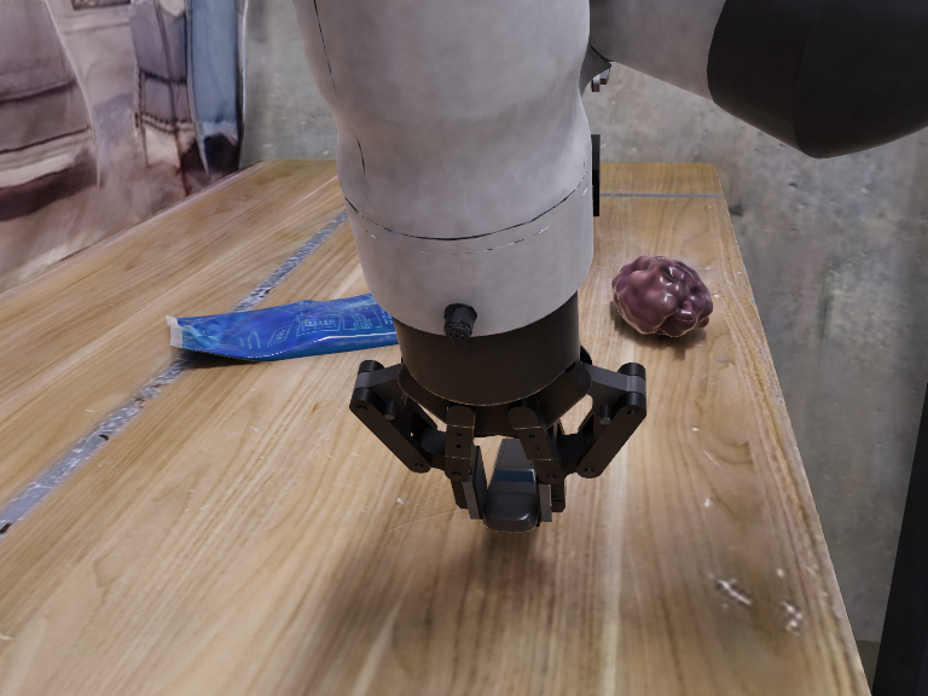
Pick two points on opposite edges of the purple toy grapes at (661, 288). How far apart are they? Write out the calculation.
Physical size ≈ 6.4 cm
Edges: (659, 334), (664, 257)
Apparent size = √((664 - 659)² + (334 - 257)²) = 77 px
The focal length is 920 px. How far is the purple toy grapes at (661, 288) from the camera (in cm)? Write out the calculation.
Depth = focal length · physical size / apparent size = 920 · 6.4 / 77 = 76.5 cm
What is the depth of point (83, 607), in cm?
46.5
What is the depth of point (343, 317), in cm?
79.0
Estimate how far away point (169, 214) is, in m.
1.219
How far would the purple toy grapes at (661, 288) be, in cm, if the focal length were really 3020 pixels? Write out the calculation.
Depth = focal length · physical size / apparent size = 3020 · 6.4 / 77 = 251.0 cm
